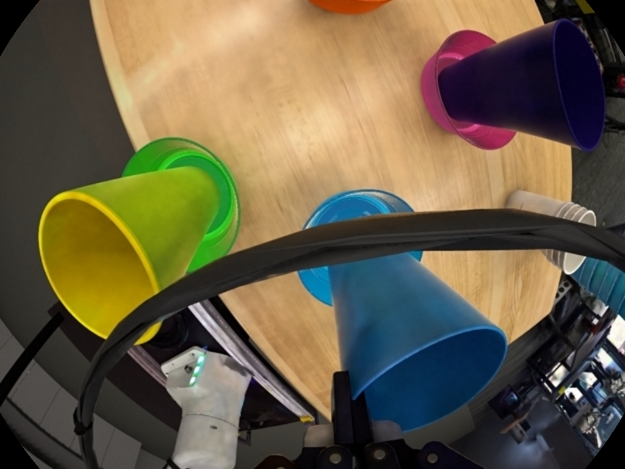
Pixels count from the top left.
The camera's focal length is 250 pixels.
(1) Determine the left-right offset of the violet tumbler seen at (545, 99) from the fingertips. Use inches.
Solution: The side offset from the fingertips to the violet tumbler seen at (545, 99) works out to 4.6 in right.
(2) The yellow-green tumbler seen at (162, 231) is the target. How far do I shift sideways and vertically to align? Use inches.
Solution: The gripper is lined up with the yellow-green tumbler seen at (162, 231) once it moves 3.4 in left and 2.7 in up.
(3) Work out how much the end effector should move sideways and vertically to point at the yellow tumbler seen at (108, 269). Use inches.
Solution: In the plane normal to the approach direction, the tool must move to align with the yellow tumbler seen at (108, 269) by 6.3 in left and 1.3 in up.
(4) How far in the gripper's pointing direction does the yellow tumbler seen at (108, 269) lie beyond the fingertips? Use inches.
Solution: In the gripper's forward direction, the gap from the tips to the yellow tumbler seen at (108, 269) measures 1.7 in.
